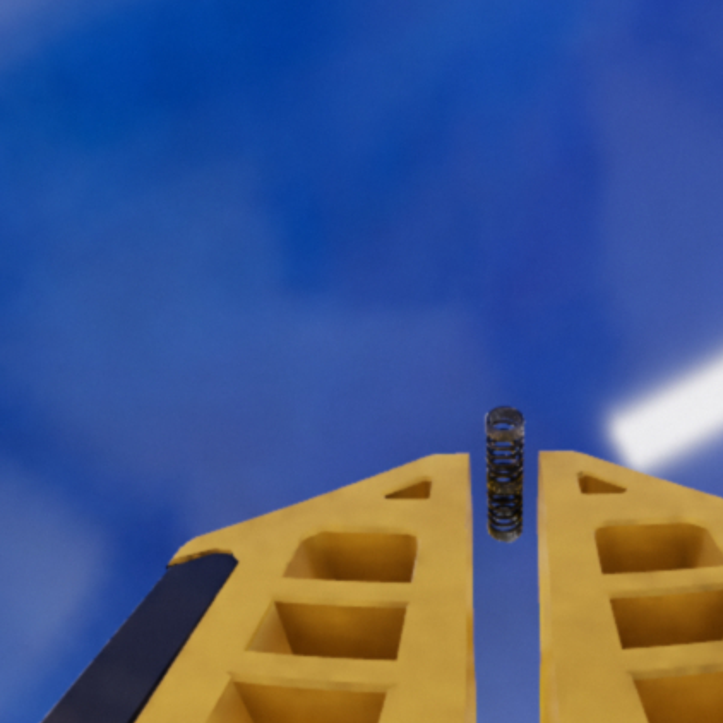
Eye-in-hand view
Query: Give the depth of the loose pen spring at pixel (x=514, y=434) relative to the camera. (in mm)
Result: 85 mm
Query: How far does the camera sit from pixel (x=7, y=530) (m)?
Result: 0.152 m
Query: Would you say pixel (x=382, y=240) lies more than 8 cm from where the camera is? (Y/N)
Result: Y
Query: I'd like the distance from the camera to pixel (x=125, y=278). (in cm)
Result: 12.0 cm
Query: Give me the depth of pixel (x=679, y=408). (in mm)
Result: 126 mm
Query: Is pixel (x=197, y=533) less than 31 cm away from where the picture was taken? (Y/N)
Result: Y
